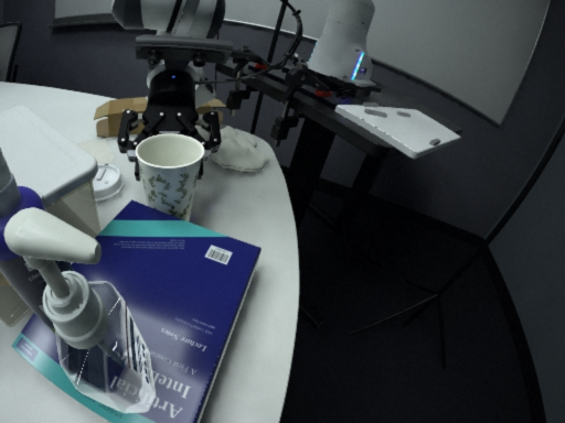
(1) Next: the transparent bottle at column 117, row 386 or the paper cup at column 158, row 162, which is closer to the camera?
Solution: the transparent bottle
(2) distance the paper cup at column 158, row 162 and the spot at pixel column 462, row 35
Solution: 169 cm
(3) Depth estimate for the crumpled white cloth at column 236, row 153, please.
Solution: 52 cm
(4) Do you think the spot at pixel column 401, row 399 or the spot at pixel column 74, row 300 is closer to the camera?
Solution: the spot at pixel column 74, row 300
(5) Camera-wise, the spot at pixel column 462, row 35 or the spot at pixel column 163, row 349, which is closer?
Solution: the spot at pixel column 163, row 349
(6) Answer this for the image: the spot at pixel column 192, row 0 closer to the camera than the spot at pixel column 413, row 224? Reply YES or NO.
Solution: YES
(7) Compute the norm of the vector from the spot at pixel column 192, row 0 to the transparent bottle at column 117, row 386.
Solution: 44 cm
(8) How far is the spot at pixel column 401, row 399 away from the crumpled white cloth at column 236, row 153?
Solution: 112 cm
